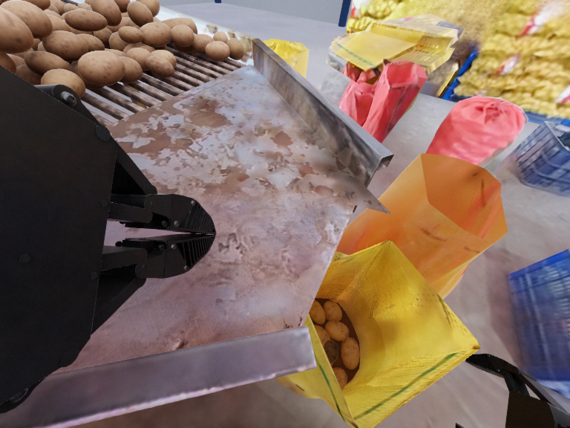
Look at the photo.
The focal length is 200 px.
How far into the scene is the point at x=7, y=250, counting from the camera? Reply in plain English.
Close to 47 millimetres.
I want to know how far the point at x=76, y=122 is from the full red sack at x=488, y=137. Reply in plain English.
It comes to 1329 millimetres.
What is the direct line distance between the point at x=7, y=250 and the point at x=5, y=129? Reply in plain English.
Somewhere around 28 millimetres.
Please tell me the depth of the full red sack at x=488, y=137 as seen from the camera. Reply in plain English.
892 millimetres from the camera.
What's the depth to the point at x=517, y=408? Reply in plain English.
That's 260 millimetres.
Camera-to-point at x=5, y=129 range? Reply in plain English.
I'd say 45 millimetres.
I'm trying to tell which is farther from the camera, the point at x=459, y=146 or the point at x=291, y=375. Reply in plain English.
The point at x=459, y=146 is further.
